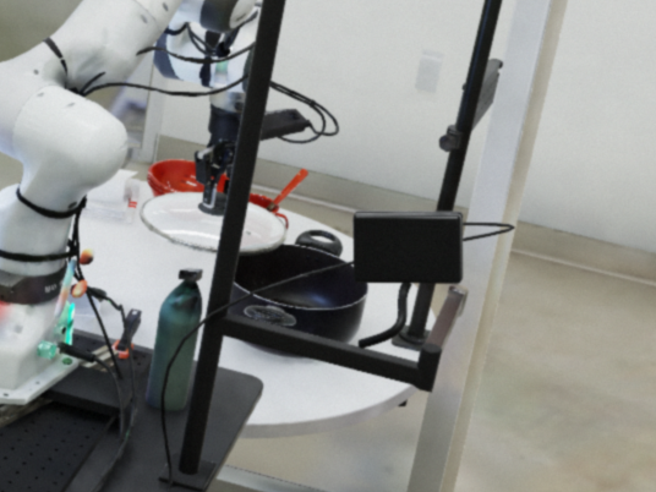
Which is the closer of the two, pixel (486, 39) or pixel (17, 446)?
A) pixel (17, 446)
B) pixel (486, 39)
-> A)
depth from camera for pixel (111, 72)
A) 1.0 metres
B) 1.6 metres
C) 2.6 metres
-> C)
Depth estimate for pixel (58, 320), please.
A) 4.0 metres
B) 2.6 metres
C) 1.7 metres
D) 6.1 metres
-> B)
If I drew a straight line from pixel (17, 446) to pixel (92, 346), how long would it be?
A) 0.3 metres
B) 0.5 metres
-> A)
